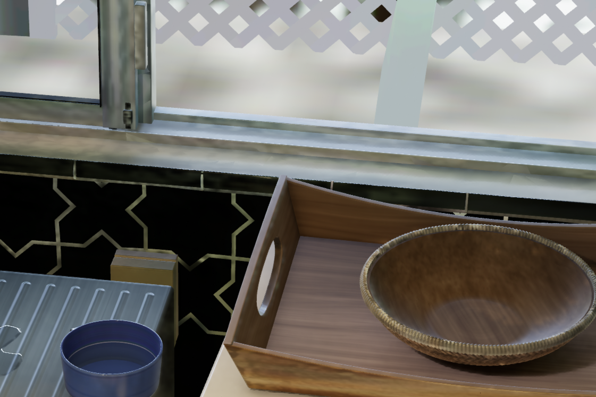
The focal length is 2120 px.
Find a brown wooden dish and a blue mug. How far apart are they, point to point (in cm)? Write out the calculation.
Brown wooden dish: at (521, 283), depth ≈ 230.1 cm
Blue mug: at (97, 368), depth ≈ 223.4 cm
Gap in the image plane ≈ 46.1 cm
Depth gap = 230.1 − 223.4 = 6.7 cm
Distance = √(gap in the image plane² + depth gap²) = √(46.1² + 6.7²) = 46.6 cm
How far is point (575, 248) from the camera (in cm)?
238.7
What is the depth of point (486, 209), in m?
2.488
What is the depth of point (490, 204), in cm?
248.4
